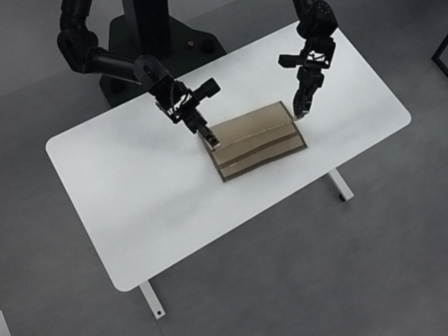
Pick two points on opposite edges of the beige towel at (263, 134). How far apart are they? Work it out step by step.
True size ≈ 33.0 cm
Endpoints: (210, 157), (294, 122)
Size in pixels = √((294 − 210)² + (157 − 122)²) = 91 px
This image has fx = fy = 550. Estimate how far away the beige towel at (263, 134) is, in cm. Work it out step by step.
Distance from the camera = focal length × true size / size in pixels = 550 × 33.0 / 91 = 199.5 cm
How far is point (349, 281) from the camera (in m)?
2.538
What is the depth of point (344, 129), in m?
2.010
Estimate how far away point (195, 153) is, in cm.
191.5
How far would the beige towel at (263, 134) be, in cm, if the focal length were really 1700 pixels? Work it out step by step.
Distance from the camera = focal length × true size / size in pixels = 1700 × 33.0 / 91 = 616.5 cm
